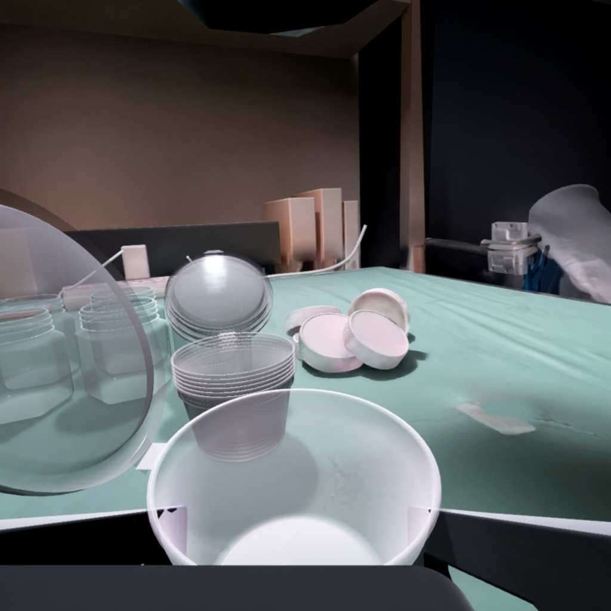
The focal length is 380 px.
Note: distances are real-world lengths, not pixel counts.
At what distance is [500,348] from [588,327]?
0.417ft

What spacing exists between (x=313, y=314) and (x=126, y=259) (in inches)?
17.53

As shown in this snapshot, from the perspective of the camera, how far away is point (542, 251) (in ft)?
2.491

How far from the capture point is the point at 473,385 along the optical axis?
0.920 feet

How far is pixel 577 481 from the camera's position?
179 mm

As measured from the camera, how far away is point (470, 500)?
17.0 cm

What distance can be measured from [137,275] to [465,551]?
68.7cm

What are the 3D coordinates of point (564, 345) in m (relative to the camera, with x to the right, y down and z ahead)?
(0.241, 0.037, 0.353)

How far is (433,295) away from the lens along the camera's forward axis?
22.97 inches

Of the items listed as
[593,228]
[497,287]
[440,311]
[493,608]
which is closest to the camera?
[493,608]

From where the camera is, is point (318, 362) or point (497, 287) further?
point (497, 287)

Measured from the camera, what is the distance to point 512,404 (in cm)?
25.2

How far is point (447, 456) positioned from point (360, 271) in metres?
0.675

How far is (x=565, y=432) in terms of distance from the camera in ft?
0.714

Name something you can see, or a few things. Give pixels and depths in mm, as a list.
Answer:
- screw cap (318, 329): 334 mm

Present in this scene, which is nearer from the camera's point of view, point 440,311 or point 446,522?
point 446,522

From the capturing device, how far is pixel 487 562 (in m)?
0.063

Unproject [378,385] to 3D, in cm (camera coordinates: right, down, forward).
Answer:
(5.6, 6.1, 28.8)
